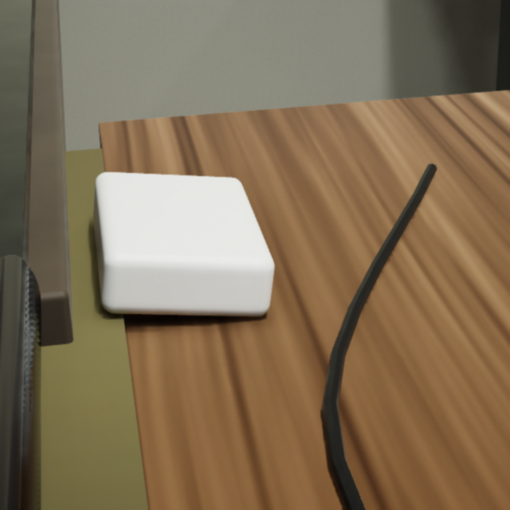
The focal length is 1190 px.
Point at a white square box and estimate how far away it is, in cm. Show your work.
Position in the image: (135, 216)
Opposite edges: (95, 242), (267, 246)
Apparent size = √((267 − 95)² + (246 − 242)²) = 172 px
Actual size ≈ 5.1 cm
Distance from the camera = focal length × actual size ÷ apparent size = 1190 × 5.1 ÷ 172 = 35.3 cm
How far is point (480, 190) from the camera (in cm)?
44.0
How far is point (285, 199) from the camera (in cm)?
43.8
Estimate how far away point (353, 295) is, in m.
0.367
